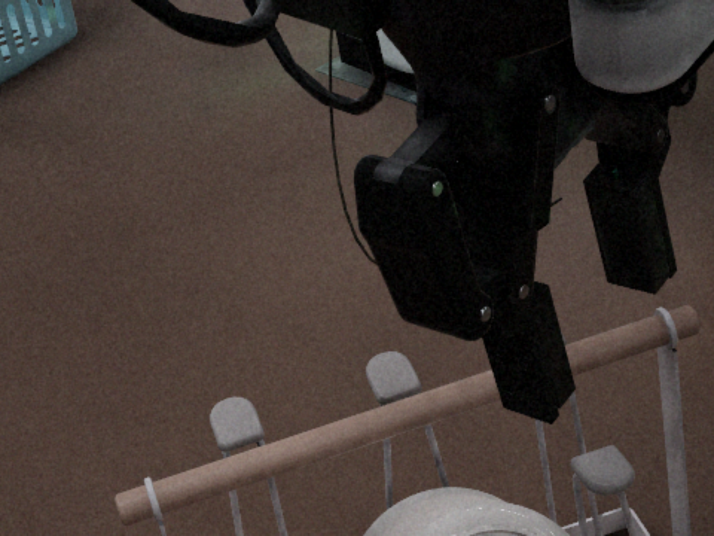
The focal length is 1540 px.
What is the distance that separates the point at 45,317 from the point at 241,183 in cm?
18.5

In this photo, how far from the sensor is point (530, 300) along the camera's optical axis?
46.1 centimetres

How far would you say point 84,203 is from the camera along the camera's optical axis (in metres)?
1.134

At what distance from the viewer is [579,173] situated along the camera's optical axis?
1.059 m

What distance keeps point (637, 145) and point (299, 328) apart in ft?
1.600

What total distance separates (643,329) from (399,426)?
4.24 inches

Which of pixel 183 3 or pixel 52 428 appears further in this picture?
pixel 183 3

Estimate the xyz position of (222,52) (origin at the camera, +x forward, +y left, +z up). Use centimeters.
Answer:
(130.7, 11.4, 18.2)

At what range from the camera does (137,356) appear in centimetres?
96.5

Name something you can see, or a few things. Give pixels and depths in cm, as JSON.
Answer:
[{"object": "white wire dish rack", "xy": [235, 419], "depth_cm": 64.9}]

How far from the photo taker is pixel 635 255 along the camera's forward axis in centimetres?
51.8

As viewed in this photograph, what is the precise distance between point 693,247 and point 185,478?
1.549ft

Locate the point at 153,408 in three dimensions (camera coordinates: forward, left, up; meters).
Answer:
(0.919, 0.121, -0.084)

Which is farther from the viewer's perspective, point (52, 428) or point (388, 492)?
point (52, 428)

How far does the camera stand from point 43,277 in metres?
1.059

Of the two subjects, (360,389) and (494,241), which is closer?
(494,241)

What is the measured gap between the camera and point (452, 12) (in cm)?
40.6

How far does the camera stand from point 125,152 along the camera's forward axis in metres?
1.188
